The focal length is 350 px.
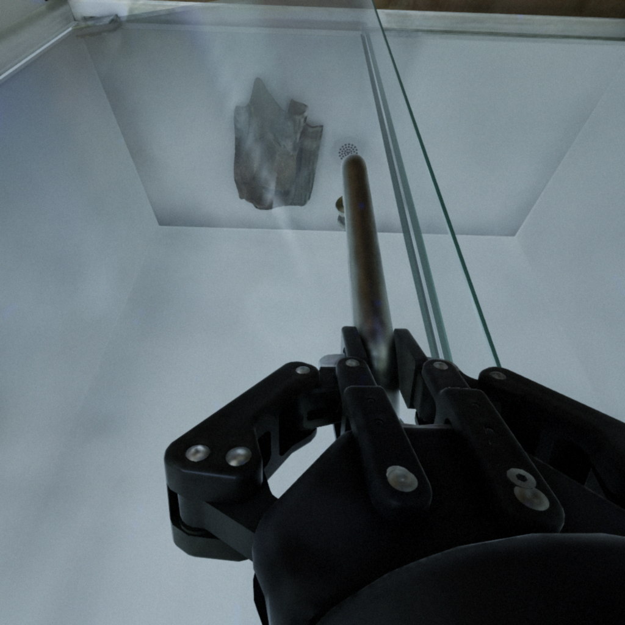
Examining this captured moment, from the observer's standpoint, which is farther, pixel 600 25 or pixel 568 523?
pixel 600 25

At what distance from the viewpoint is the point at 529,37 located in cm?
93.4

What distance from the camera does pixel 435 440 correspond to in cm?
9.3

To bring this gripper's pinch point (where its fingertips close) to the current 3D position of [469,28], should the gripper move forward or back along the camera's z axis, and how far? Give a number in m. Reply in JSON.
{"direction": "forward", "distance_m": 0.772}

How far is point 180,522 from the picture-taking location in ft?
0.280

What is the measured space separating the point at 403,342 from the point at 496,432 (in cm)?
6.9

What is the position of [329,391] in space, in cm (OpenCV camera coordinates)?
(0.6, 2.8, 12.2)

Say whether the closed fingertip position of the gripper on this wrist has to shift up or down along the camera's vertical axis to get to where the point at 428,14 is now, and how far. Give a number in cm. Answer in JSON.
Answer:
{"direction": "up", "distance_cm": 80.6}

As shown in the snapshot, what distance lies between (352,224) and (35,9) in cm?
111.7

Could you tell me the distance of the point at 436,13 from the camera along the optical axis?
0.922m

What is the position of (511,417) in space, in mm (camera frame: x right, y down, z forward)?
(72, 38, 127)

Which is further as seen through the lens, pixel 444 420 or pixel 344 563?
pixel 444 420

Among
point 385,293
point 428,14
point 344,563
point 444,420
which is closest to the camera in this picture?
point 344,563

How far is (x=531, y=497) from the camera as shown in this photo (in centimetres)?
6.9

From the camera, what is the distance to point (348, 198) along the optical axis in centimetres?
22.4

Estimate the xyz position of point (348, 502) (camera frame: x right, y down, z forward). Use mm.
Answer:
(8, 40, 73)

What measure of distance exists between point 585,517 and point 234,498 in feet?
0.244

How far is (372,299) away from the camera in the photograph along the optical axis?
16.9cm

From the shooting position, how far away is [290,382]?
11.3 cm

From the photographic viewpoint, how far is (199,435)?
0.088 meters

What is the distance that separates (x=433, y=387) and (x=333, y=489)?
0.055m

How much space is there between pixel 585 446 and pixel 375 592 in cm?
8.9

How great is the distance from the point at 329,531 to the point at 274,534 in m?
0.011

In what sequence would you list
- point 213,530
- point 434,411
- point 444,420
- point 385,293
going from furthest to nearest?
point 385,293 > point 434,411 > point 444,420 > point 213,530

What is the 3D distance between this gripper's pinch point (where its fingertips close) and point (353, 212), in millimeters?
87

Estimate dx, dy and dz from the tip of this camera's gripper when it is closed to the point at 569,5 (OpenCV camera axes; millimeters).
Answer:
(642, -817, 737)

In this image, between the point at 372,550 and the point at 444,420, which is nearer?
the point at 372,550
